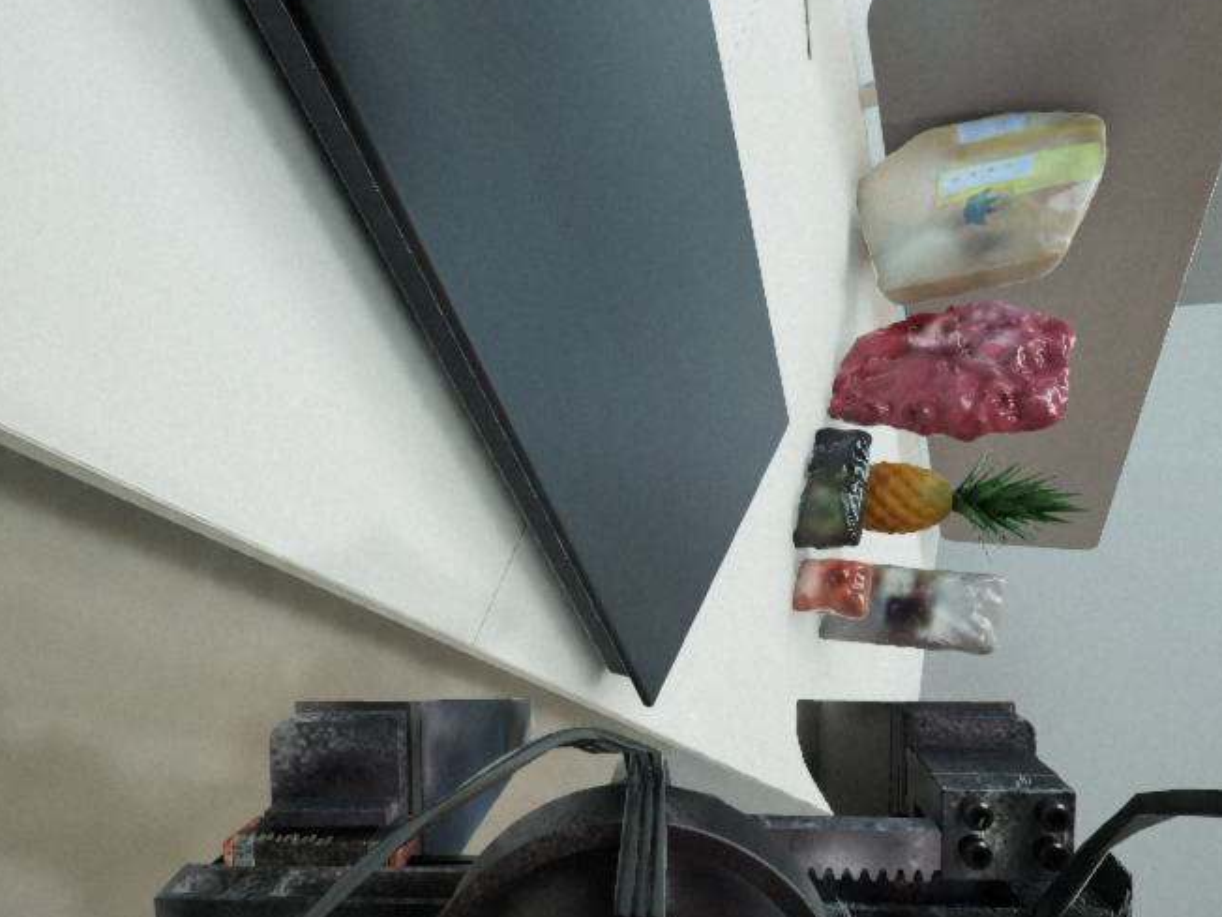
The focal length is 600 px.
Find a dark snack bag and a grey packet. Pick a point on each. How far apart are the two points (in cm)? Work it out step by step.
Dark snack bag: pixel (833, 456), depth ≈ 55.2 cm
Grey packet: pixel (949, 614), depth ≈ 57.6 cm
Difference across the image ≈ 19.1 cm
Depth difference = 57.6 - 55.2 = 2.4 cm
Distance = √(difference across the image² + depth difference²) = √(19.1² + 2.4²) = 19.3 cm
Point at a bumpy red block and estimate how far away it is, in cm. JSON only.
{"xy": [977, 377], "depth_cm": 54.9}
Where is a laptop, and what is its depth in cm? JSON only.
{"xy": [572, 134], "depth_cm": 21.2}
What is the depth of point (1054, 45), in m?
0.569
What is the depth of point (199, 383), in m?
0.146
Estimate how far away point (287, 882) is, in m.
0.112
